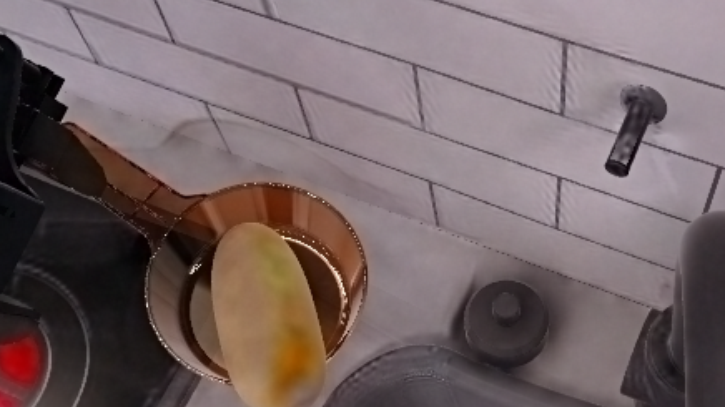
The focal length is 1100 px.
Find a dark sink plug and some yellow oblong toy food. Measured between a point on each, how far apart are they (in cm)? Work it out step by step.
Dark sink plug: at (506, 319), depth ≈ 40.1 cm
Yellow oblong toy food: at (290, 376), depth ≈ 36.6 cm
Difference across the image ≈ 7.6 cm
Depth difference = 40.1 − 36.6 = 3.5 cm
Total distance = √(difference across the image² + depth difference²) = √(7.6² + 3.5²) = 8.4 cm
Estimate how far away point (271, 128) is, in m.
0.430
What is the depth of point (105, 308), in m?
0.435
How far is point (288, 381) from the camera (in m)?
0.365
